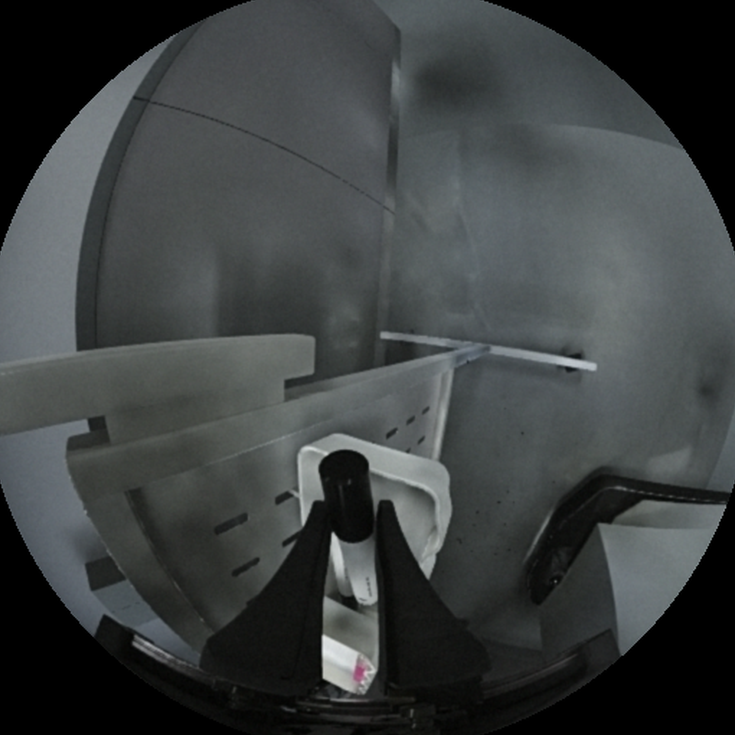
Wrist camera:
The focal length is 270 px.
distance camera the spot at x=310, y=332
55.8 centimeters.
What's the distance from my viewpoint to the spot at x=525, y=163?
49.3 centimeters.
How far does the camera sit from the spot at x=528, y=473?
61.2 centimeters.
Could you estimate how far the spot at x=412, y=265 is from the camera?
74.5 centimeters.
